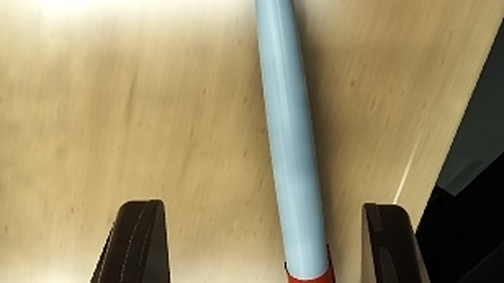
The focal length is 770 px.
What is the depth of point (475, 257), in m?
0.863
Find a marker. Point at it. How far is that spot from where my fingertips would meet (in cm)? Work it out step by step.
Where the fingertips would meet: pixel (265, 254), depth ≈ 12.2 cm
Marker: pixel (305, 244), depth ≈ 19.6 cm
Ahead = object depth - fingertip depth = 19.6 - 12.2 = 7.4 cm
Right of the fingertips ≈ 0.9 cm
Down from the fingertips ≈ 1.6 cm
Straight-line distance = √(ahead² + right² + down²) = √(7.4² + 0.9² + 1.6²) = 7.6 cm
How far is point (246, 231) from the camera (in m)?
0.210
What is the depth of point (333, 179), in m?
0.201
